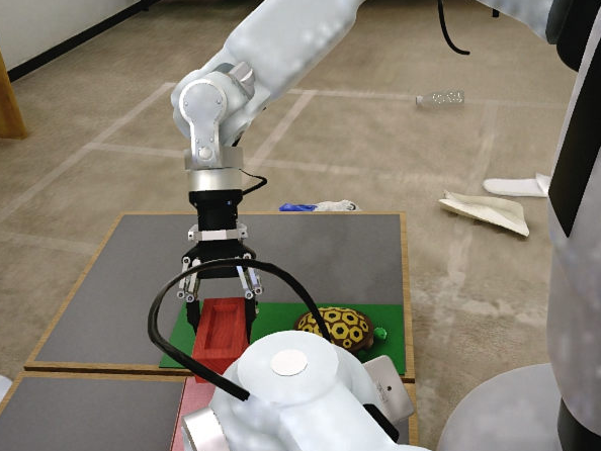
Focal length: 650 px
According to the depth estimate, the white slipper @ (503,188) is 1.9 m from the camera.
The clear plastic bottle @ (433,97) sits 2.4 m from the camera.
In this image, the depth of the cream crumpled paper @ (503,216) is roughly 1.7 m.
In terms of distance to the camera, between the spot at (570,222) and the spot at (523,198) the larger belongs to the spot at (523,198).
